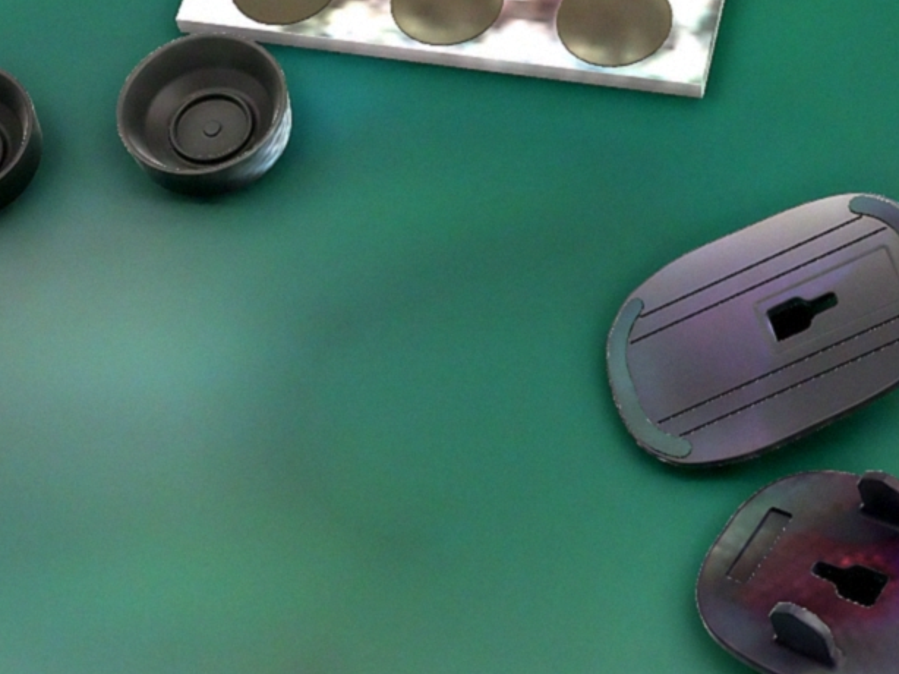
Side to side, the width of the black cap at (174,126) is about 0.069 m.
